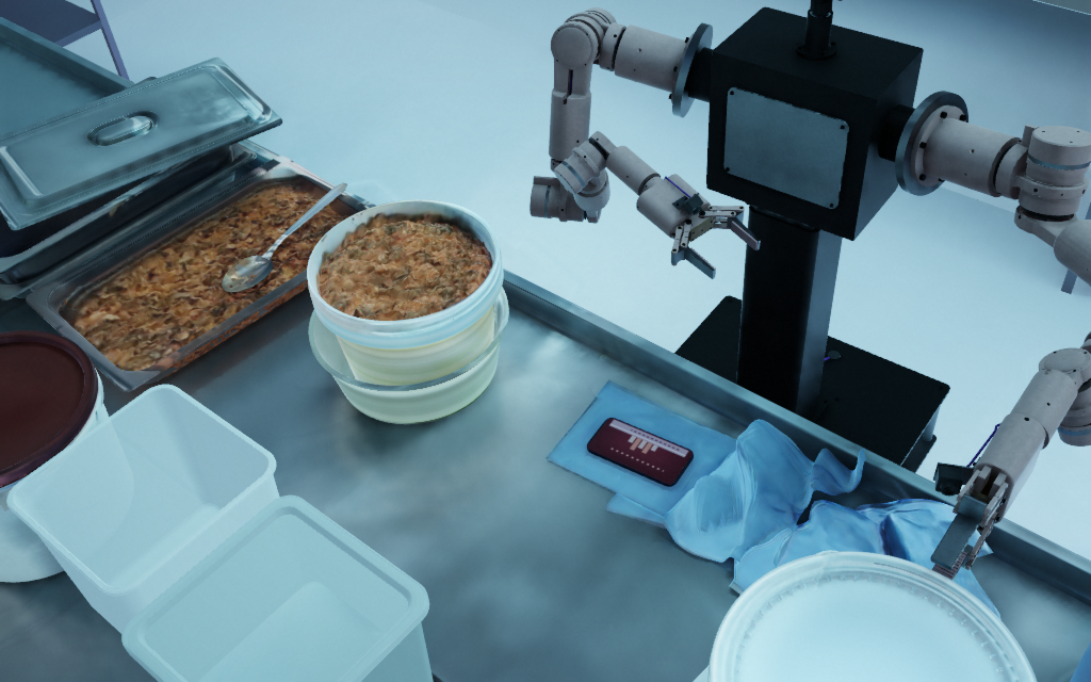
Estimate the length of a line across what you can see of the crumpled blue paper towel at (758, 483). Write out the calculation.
Physical size ≈ 14.0 cm
Opposite edges: (728, 453), (796, 521)
Apparent size = √((796 - 728)² + (521 - 453)²) = 96 px
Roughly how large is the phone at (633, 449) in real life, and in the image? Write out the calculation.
Physical size ≈ 14.4 cm
Opposite edges: (595, 433), (684, 470)
Apparent size = √((684 - 595)² + (470 - 433)²) = 96 px
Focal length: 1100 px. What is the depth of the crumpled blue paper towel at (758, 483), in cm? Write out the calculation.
Depth = focal length × physical size / apparent size = 1100 × 14.0 / 96 = 160.4 cm
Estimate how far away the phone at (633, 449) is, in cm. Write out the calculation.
Depth = focal length × physical size / apparent size = 1100 × 14.4 / 96 = 165.0 cm
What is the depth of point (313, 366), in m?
1.776
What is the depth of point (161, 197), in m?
2.023
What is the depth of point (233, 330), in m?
1.826
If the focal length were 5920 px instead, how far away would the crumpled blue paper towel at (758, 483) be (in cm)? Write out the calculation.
Depth = focal length × physical size / apparent size = 5920 × 14.0 / 96 = 863.3 cm
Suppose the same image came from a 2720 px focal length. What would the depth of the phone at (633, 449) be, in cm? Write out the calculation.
Depth = focal length × physical size / apparent size = 2720 × 14.4 / 96 = 408.0 cm
